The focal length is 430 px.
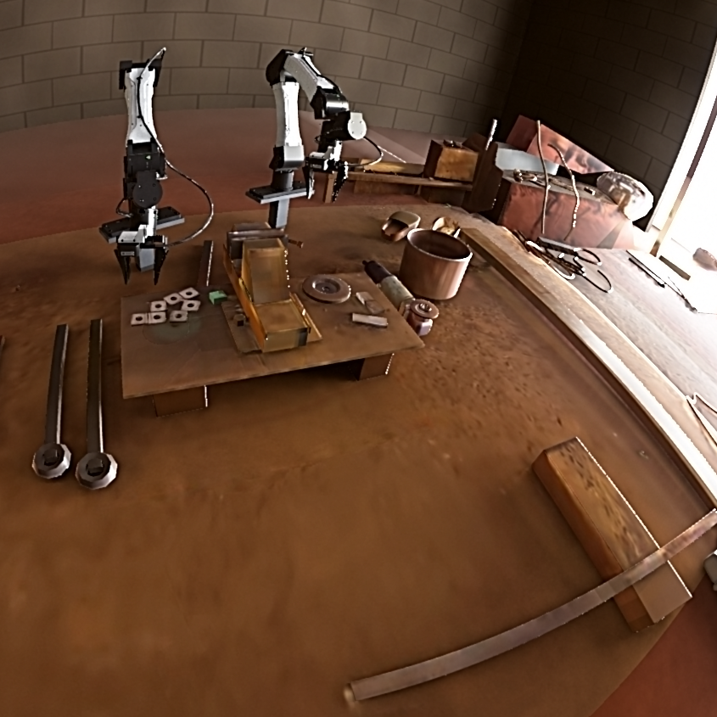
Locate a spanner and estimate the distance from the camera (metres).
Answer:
(50, 456), 0.549 metres

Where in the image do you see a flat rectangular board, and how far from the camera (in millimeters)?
[204,348], 669 millimeters

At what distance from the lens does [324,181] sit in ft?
5.650

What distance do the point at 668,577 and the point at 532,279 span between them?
3.171 ft

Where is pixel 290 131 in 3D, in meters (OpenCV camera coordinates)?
(-0.187, -0.647, 1.085)

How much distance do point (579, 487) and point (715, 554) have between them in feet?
1.323

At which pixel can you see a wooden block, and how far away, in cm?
[616, 551], 58.6 cm

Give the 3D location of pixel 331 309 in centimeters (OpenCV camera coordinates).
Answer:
(-5.3, -9.6, 82.1)

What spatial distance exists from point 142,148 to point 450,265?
78.5 cm

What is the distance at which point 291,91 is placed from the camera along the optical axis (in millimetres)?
1036

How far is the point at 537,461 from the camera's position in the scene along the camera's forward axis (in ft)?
2.452

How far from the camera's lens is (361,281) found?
923 mm

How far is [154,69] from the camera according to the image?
671mm

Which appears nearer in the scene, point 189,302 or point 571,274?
point 189,302

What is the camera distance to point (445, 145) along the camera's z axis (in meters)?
1.595

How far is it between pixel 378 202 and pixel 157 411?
1275mm

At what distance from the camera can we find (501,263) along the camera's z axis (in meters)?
1.316

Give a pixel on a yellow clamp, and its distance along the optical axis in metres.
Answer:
(270, 299), 0.713 metres

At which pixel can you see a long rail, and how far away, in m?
(624, 386), 0.966 m

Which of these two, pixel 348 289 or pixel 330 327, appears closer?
pixel 330 327

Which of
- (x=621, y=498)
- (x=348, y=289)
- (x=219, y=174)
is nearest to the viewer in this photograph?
(x=621, y=498)

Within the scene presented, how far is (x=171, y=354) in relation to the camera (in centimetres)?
64.2

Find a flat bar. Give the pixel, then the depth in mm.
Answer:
(544, 625), 496 mm
